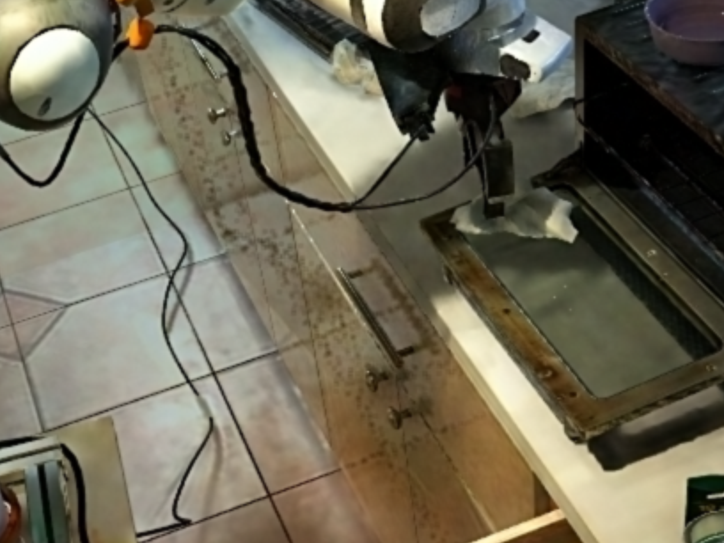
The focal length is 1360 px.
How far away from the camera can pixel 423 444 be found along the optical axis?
1726mm

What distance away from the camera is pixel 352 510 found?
245.7 centimetres

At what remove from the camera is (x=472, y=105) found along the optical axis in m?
1.32

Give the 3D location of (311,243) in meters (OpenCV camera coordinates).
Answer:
(-0.074, -0.040, 1.981)

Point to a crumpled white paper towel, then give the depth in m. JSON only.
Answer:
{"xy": [542, 212], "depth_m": 1.407}

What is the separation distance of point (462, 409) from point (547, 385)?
0.24m

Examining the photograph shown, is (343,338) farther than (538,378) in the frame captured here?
Yes

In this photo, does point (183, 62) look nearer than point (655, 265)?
No

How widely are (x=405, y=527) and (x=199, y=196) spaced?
117.5 centimetres

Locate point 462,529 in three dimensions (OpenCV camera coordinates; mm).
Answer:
(122, 316, 1679)

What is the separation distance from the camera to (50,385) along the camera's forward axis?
109.73 inches

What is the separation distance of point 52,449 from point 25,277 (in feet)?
5.26

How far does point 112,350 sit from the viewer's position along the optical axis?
284.9cm

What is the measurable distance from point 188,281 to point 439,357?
1553mm

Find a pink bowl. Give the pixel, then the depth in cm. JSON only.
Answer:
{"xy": [705, 23], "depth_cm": 134.5}

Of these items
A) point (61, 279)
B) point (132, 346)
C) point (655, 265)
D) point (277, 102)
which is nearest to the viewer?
point (655, 265)

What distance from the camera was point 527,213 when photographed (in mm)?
1410

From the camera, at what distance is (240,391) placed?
8.913 ft

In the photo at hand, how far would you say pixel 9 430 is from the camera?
106.36 inches
